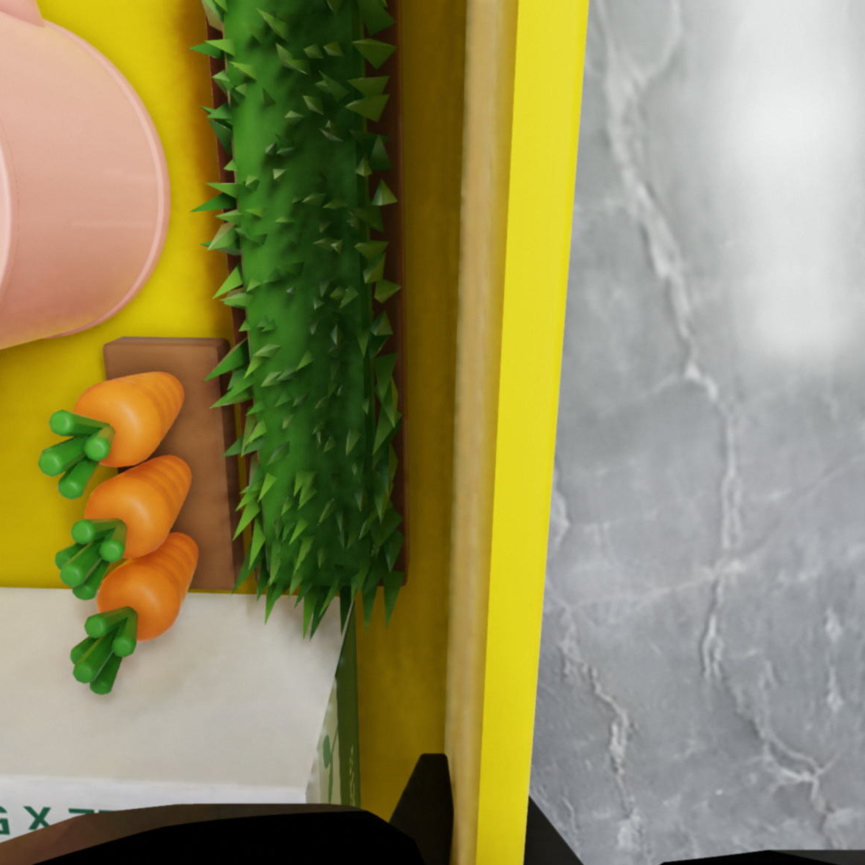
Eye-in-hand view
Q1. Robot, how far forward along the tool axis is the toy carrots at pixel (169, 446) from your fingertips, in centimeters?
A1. ~4.3 centimeters

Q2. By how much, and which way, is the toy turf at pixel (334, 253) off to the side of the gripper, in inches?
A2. Left: 0.7 inches

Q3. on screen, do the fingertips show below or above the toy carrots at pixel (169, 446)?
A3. Below

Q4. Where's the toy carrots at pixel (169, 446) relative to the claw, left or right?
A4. Left

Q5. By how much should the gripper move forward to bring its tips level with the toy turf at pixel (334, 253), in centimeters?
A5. ~2.7 centimeters

